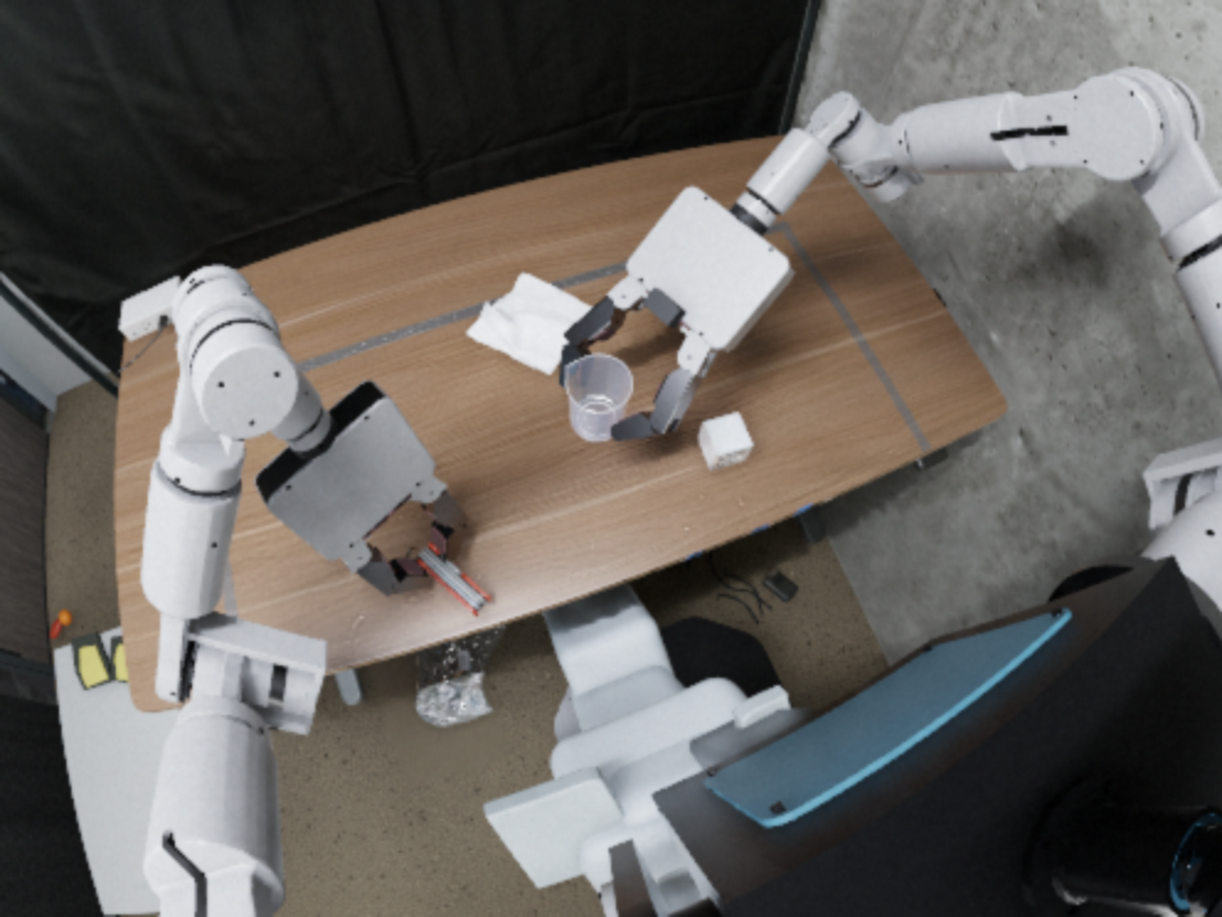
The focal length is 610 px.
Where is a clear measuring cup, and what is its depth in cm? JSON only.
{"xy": [597, 393], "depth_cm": 76.9}
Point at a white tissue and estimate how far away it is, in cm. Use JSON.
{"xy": [513, 319], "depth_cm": 90.8}
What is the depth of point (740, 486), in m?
0.814
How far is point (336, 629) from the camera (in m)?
0.671
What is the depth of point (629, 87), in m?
1.003
